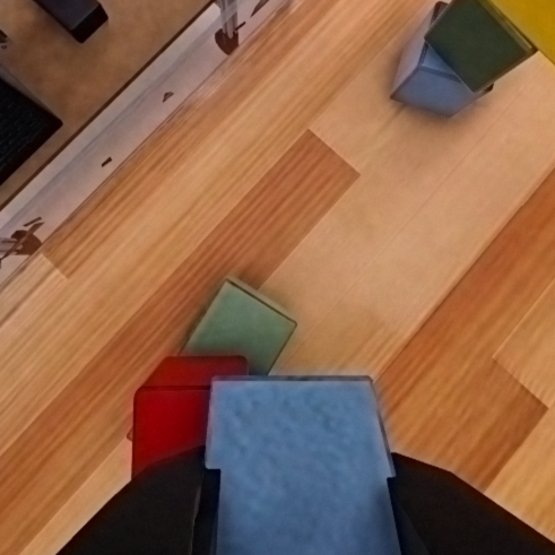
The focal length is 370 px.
sensor-to-spot at pixel x=128, y=370 distance:
0.157 m.
the blue block located at x=276, y=510 z distance from camera:
0.060 m.
the spot at pixel x=312, y=395 depth value:
0.070 m.
the green block located at x=487, y=51 camera depth:
0.110 m.
dist the green block located at x=487, y=51 to the blue block located at x=276, y=510:
0.133 m.
distance from camera to the spot at pixel x=321, y=107:
0.154 m.
range the spot at pixel x=321, y=107 to the spot at pixel x=193, y=214:
0.073 m.
the spot at pixel x=69, y=520 range from camera:
0.161 m.
